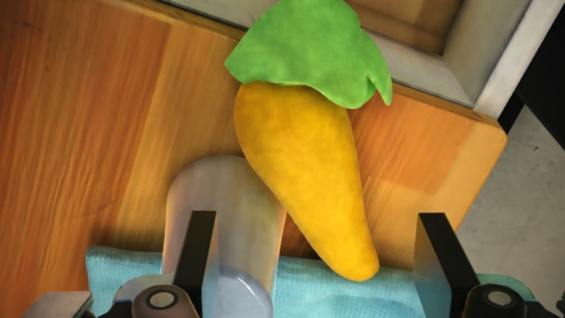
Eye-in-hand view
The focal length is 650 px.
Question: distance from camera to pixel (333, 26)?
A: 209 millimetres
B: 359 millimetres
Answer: A

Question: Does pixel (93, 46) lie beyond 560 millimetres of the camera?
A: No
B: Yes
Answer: A

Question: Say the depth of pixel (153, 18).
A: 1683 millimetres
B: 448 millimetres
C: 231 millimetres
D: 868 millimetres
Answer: C

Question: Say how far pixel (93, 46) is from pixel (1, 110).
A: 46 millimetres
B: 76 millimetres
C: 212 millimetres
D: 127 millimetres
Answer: A

